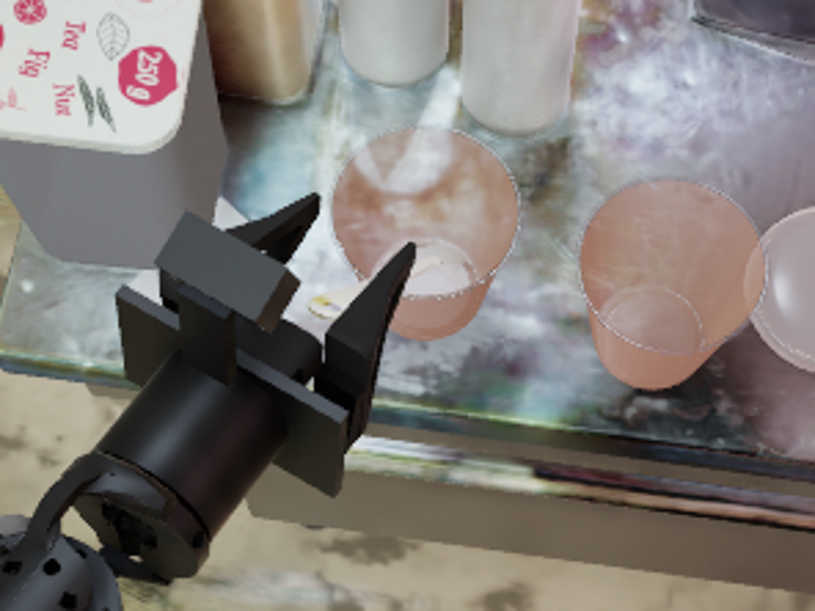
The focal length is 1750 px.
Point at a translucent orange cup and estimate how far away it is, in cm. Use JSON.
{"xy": [659, 257], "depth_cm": 92.6}
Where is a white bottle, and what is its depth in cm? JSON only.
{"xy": [395, 48], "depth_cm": 93.7}
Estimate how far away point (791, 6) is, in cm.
100.2
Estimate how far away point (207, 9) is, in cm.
88.3
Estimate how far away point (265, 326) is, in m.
0.614
